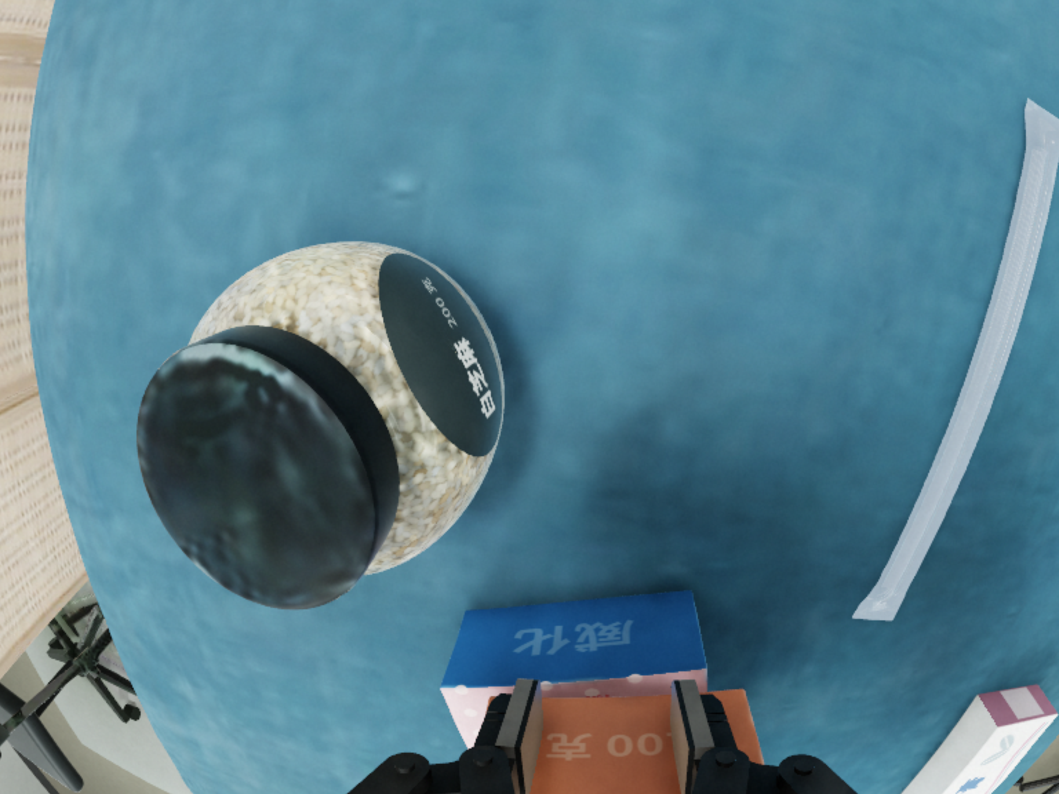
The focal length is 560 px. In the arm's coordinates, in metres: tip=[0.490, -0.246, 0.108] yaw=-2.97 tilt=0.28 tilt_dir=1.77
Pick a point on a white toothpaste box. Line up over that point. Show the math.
White toothpaste box: pixel (992, 749)
Going straight down, the gripper lands at: (606, 582)
Error right in the picture ≈ 0.231 m
Error up in the picture ≈ -0.131 m
Picture right, in the arm's axes = (cos(yaw), sin(yaw)) = (cos(-2.97), sin(-2.97)) = (-0.985, -0.171)
Picture up, in the arm's axes = (-sin(yaw), cos(yaw)) = (0.171, -0.985)
Move = error right × picture right + error up × picture up = 0.231 × (-0.985, -0.171) + (-0.131) × (0.171, -0.985) = (-0.250, 0.090) m
Target = tip + move = (0.490, -0.246) + (-0.250, 0.090) = (0.240, -0.156) m
Distance to move = √((-0.250)² + 0.090²) = 0.266 m
Lined up already (within 0.02 m)? 0.266 ≥ 0.02, so no
